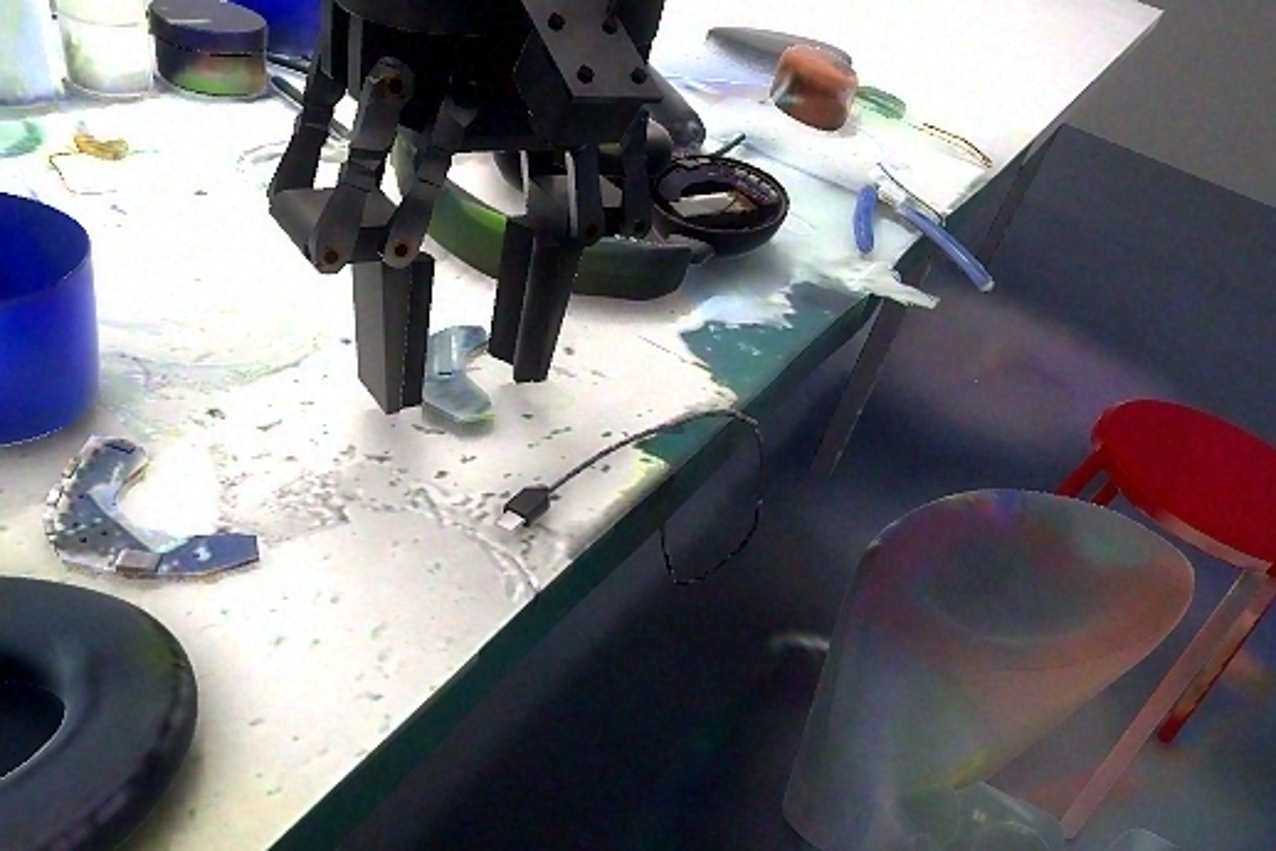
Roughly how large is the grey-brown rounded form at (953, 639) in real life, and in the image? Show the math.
Actual size ≈ 44.9 cm
Opposite edges: (794, 763), (1117, 513)
Size in pixels = √((1117 − 794)² + (763 − 513)²) = 408 px
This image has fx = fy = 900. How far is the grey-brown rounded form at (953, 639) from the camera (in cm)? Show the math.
Depth = focal length × actual size / size in pixels = 900 × 44.9 / 408 = 99.0 cm
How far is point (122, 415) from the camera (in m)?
0.278
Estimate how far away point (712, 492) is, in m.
1.534
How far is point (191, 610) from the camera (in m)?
0.231
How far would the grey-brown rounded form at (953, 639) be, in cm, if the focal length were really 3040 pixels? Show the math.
Depth = focal length × actual size / size in pixels = 3040 × 44.9 / 408 = 334.5 cm
